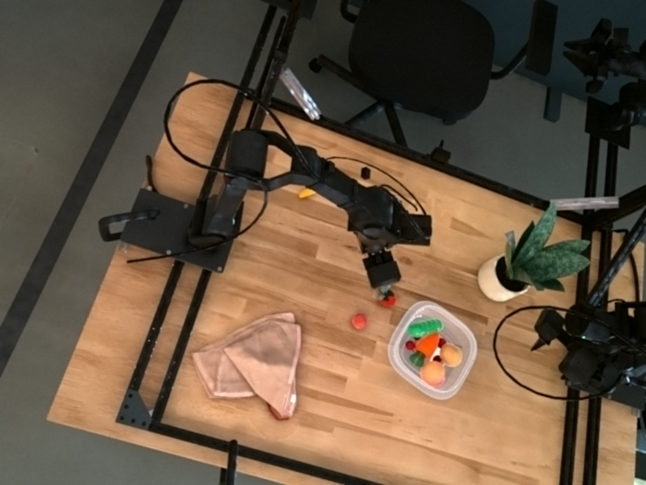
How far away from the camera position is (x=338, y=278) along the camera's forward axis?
1.287 m

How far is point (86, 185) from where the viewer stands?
1.976 meters

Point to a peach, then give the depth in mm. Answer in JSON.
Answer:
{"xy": [431, 372], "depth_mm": 1219}

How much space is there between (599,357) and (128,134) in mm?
1656

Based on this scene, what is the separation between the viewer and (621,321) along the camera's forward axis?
1012mm

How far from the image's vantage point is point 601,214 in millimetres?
1444

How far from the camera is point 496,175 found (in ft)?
8.013

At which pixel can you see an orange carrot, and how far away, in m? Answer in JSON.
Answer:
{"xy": [429, 349], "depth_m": 1.245}

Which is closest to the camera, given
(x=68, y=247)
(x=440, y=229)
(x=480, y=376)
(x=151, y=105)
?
(x=480, y=376)

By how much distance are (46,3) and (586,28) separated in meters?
2.028

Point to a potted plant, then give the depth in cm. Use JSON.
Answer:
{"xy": [513, 269], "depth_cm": 126.6}

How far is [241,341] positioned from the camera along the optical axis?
3.808 ft

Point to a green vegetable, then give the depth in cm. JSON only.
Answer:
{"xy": [433, 328], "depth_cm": 125.5}

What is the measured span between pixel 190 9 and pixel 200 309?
154.9 centimetres

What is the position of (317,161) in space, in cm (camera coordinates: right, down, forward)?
(-0.9, -11.9, 87.0)

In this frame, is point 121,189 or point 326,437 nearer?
point 326,437

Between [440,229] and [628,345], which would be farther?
[440,229]

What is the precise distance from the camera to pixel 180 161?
1275 mm

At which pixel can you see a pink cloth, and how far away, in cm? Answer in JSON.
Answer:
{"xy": [221, 372], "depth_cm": 113.8}

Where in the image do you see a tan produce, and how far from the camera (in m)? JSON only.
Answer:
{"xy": [450, 358], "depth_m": 1.248}

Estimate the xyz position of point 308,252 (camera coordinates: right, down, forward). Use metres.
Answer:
(-0.031, 0.023, 1.288)

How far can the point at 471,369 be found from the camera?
1.304 m

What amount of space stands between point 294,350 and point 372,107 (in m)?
1.301
